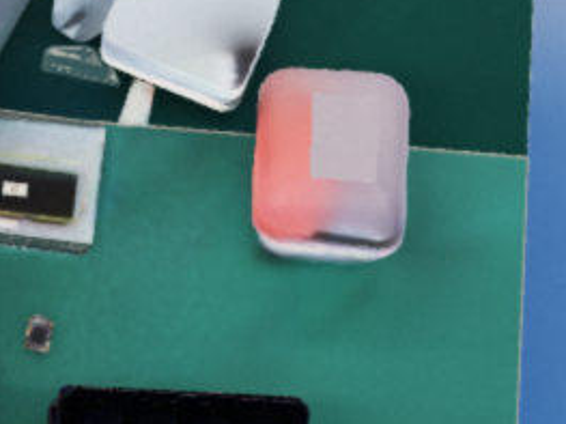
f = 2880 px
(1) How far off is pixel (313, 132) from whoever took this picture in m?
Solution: 4.34
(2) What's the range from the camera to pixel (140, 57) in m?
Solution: 4.45
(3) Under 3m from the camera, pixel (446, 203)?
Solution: no
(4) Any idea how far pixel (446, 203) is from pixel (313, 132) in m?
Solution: 0.34
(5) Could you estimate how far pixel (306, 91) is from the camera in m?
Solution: 4.35
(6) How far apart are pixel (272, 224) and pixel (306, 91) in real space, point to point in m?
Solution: 0.21
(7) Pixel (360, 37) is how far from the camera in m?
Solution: 4.62
